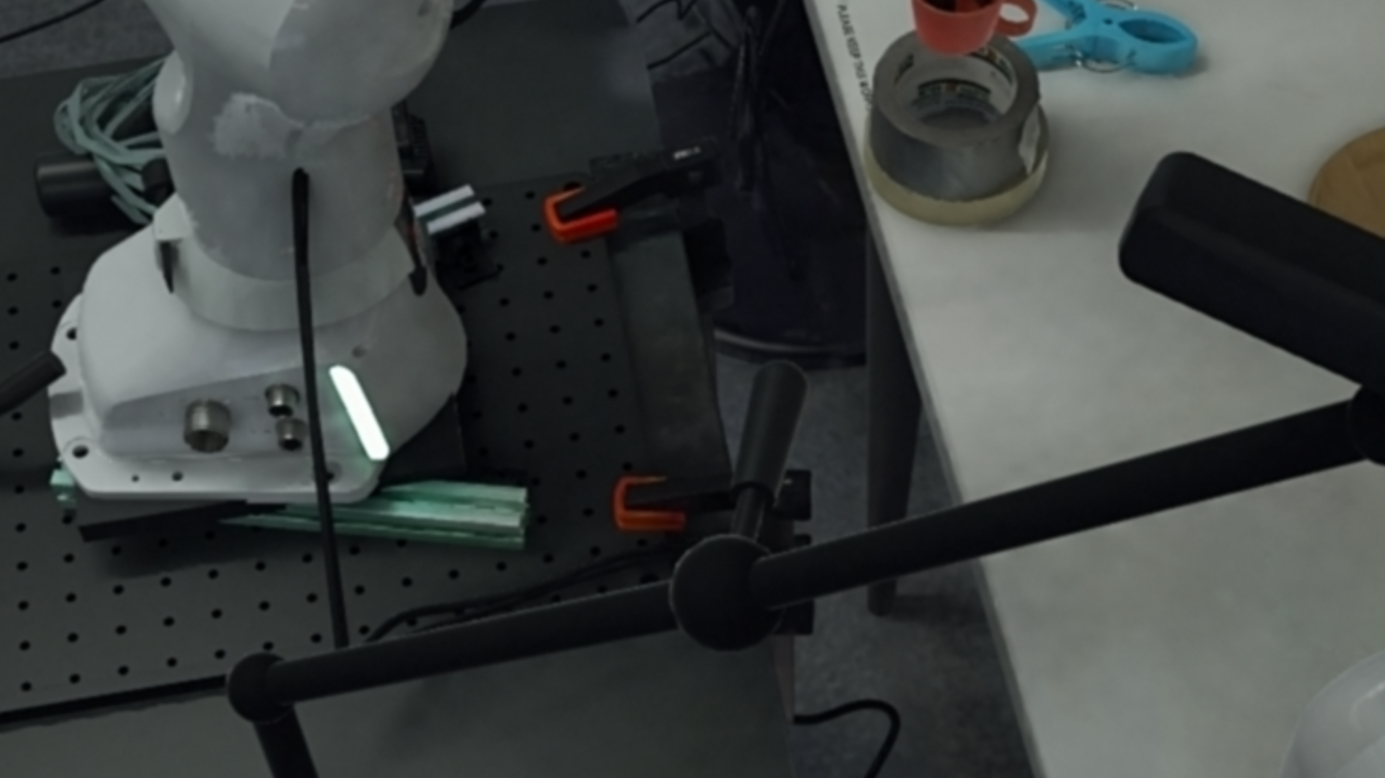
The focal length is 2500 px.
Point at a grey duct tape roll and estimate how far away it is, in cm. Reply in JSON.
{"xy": [994, 162], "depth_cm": 153.0}
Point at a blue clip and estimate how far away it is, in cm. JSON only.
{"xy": [1111, 32], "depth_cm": 162.2}
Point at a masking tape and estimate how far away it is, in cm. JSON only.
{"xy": [945, 212], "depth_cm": 156.0}
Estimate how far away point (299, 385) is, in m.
1.273
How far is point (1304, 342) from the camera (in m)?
0.694
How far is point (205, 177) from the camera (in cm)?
116.6
